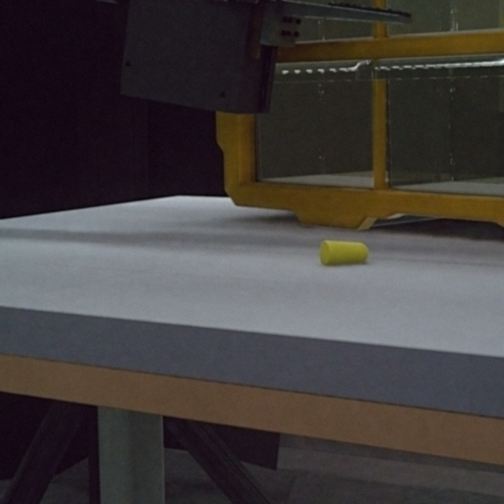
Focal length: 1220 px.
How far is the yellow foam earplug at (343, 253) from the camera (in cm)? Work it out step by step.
True size ≈ 2.5 cm
Endpoints: (319, 253), (368, 253)
Size in the image = 368 − 319 = 49 px
Distance = focal length × true size ÷ size in the image = 1220 × 2.5 ÷ 49 = 62.2 cm
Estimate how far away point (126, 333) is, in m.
0.475
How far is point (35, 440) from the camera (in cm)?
188.7
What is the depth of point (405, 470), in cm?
235.7
